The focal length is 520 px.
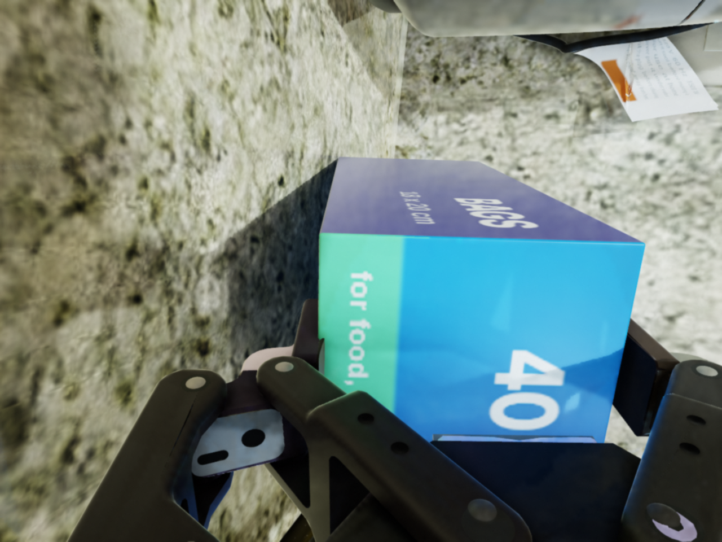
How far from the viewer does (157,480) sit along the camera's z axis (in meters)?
0.082

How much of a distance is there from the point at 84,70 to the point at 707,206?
0.383 metres

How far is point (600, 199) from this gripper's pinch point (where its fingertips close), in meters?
0.259

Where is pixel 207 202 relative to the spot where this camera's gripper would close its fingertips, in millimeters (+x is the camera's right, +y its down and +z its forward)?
(-84, -38, 10)

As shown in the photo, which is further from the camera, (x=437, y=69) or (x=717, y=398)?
(x=437, y=69)

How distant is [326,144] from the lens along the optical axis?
0.913 feet

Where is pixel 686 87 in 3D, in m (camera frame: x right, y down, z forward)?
(0.208, -0.117, 0.330)

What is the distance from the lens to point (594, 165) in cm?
37.4

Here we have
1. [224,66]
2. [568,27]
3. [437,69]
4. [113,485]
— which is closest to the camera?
[113,485]

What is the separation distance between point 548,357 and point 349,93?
8.57 inches

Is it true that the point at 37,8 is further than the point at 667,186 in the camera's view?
No

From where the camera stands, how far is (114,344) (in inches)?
5.77

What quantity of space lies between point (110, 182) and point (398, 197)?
8.7 centimetres

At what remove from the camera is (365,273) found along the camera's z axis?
125mm

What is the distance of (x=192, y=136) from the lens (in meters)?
0.168

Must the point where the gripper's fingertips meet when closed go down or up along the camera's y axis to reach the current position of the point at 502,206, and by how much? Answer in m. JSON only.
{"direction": "up", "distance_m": 0.035}

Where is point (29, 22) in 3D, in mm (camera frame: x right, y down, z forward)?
(-71, -53, 111)

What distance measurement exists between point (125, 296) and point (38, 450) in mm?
44

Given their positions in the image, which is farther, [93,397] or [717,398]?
[93,397]

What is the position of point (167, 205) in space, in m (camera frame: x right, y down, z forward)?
(-0.060, -0.020, 0.161)

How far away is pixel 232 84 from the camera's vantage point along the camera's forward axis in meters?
0.186

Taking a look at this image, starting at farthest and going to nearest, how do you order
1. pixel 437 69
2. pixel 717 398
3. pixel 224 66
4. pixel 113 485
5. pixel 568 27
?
pixel 437 69 > pixel 568 27 > pixel 224 66 > pixel 717 398 > pixel 113 485

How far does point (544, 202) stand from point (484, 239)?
0.061 m

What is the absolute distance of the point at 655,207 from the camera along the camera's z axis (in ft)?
1.198

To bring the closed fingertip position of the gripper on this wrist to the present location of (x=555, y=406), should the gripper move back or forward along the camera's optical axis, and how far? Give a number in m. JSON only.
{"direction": "back", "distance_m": 0.033}

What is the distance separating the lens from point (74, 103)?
12.4cm

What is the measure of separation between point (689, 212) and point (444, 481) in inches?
14.31
